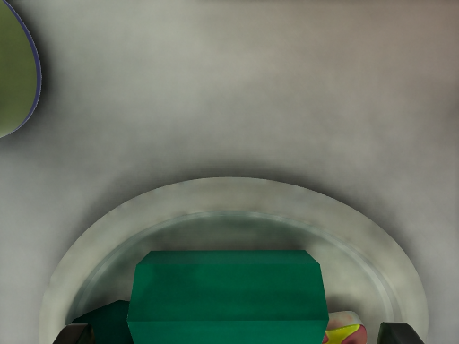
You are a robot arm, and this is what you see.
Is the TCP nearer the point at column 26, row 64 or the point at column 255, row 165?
point at column 255, row 165
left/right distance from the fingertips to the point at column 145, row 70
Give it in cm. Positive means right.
-3.0
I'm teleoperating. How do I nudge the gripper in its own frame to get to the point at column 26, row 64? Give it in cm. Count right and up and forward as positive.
[-6.1, 7.5, 2.0]
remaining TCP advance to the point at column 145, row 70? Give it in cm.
3.0
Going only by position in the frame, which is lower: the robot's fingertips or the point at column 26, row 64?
the robot's fingertips
